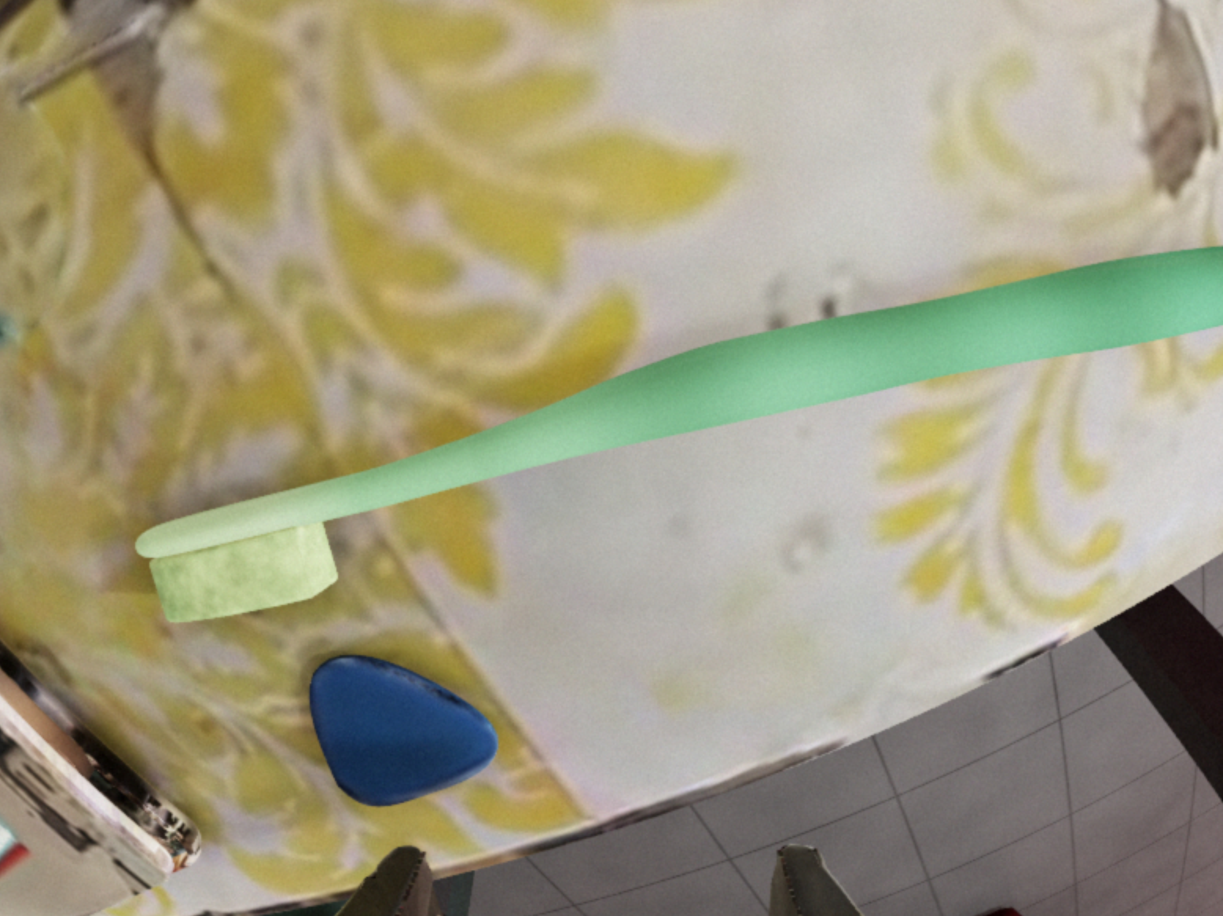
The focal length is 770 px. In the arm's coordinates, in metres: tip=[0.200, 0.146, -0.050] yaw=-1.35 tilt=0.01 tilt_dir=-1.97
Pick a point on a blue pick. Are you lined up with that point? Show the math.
Blue pick: pixel (426, 725)
Going straight down, the gripper lands at: (603, 723)
Offset right in the picture ≈ -0.028 m
Offset up in the picture ≈ 0.001 m
Picture right, in the arm's axes = (cos(yaw), sin(yaw)) = (cos(-1.35), sin(-1.35)) = (0.219, -0.976)
Picture up, in the arm's axes = (-sin(yaw), cos(yaw)) = (0.976, 0.219)
Move = offset right × picture right + offset up × picture up = -0.028 × (0.219, -0.976) + 0.001 × (0.976, 0.219) = (-0.005, 0.028) m
Target = tip + move = (0.200, 0.146) + (-0.005, 0.028) = (0.195, 0.174) m
Distance to move = √((-0.005)² + 0.028²) = 0.028 m
Lined up (within 0.02 m)? 0.028 ≥ 0.02, so no
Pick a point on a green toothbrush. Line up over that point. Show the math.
Green toothbrush: pixel (896, 349)
Going straight down, the gripper lands at: (603, 723)
Offset right in the picture ≈ 0.034 m
Offset up in the picture ≈ 0.064 m
Picture right, in the arm's axes = (cos(yaw), sin(yaw)) = (cos(-1.35), sin(-1.35)) = (0.219, -0.976)
Picture up, in the arm's axes = (-sin(yaw), cos(yaw)) = (0.976, 0.219)
Move = offset right × picture right + offset up × picture up = 0.034 × (0.219, -0.976) + 0.064 × (0.976, 0.219) = (0.070, -0.019) m
Target = tip + move = (0.200, 0.146) + (0.070, -0.019) = (0.270, 0.127) m
Distance to move = √(0.070² + (-0.019)²) = 0.073 m
Lined up already (within 0.02 m)? 0.073 ≥ 0.02, so no
